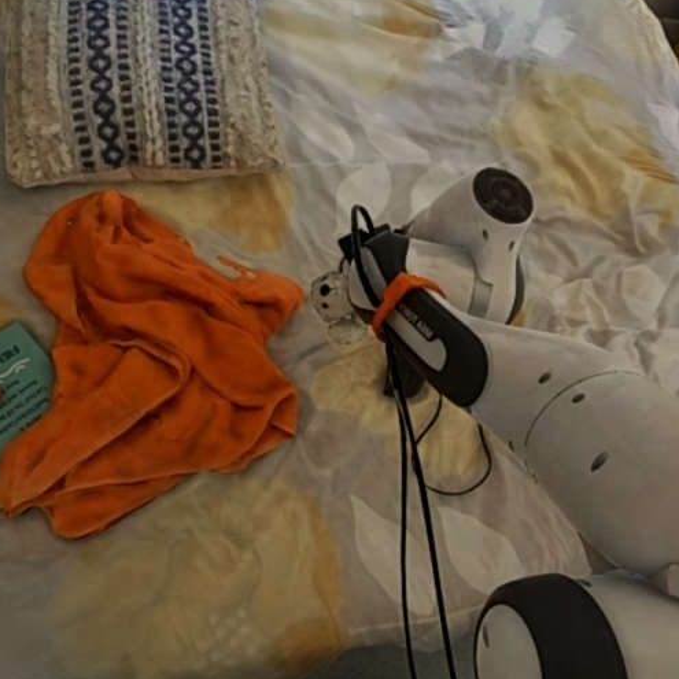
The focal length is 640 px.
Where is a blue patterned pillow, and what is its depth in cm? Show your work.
Location: (189, 61)
Edges: (5, 75), (265, 64)
Size in pixels = √((265 - 5)² + (75 - 64)²) = 260 px
Real size ≈ 45.8 cm
Distance from the camera = focal length · real size / size in pixels = 640 · 45.8 / 260 = 112.7 cm
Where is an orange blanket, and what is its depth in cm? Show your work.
Location: (184, 408)
Edges: (52, 358), (297, 395)
Size in pixels = √((297 - 52)² + (395 - 358)²) = 248 px
Real size ≈ 37.0 cm
Distance from the camera = focal length · real size / size in pixels = 640 · 37.0 / 248 = 95.5 cm
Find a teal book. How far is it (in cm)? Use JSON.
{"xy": [4, 369], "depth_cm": 94.5}
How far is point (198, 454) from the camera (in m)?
0.940
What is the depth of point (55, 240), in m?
1.061
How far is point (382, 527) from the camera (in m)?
0.975
